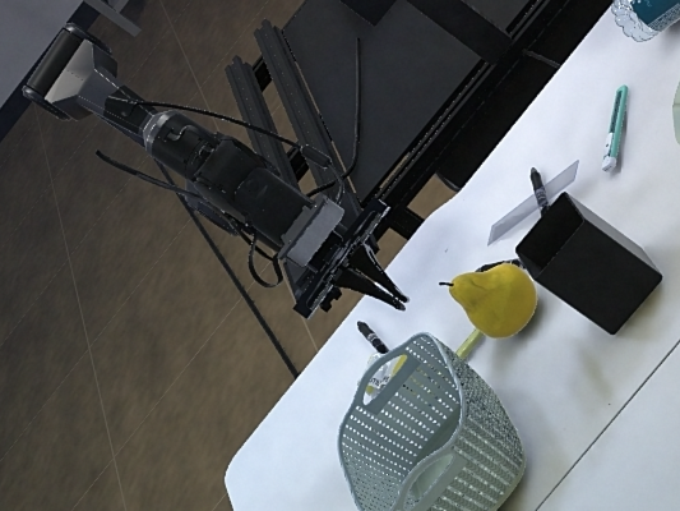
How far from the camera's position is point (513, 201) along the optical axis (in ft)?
7.859

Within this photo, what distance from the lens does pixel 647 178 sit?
2.188m

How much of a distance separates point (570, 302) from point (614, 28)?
0.485 m

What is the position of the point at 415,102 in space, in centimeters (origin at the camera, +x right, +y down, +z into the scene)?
(9.5, -19.2, 278.1)

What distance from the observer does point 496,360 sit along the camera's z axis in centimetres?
223.0

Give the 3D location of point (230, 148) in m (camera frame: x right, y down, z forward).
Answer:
(-0.115, -0.111, 2.309)

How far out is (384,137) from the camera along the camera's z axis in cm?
280.0

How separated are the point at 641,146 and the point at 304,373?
0.551 meters

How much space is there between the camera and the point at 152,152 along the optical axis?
2.349 meters

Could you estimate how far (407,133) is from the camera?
2748 millimetres

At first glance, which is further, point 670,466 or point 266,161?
point 266,161

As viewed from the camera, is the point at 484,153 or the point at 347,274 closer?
the point at 347,274

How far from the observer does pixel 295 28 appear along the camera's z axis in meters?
3.302

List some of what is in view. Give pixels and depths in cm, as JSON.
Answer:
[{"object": "black pen holder", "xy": [568, 229], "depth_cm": 210.2}, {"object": "yellow pear", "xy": [500, 286], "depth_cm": 219.6}, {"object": "green basket", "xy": [480, 446], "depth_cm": 202.8}, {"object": "turquoise knife", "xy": [606, 166], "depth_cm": 224.2}, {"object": "clear ruler", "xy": [546, 192], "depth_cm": 230.9}]

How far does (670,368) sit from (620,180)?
31.5 cm

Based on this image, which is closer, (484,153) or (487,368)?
(487,368)

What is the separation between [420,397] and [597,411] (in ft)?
0.820

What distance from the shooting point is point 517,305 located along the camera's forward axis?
2196mm
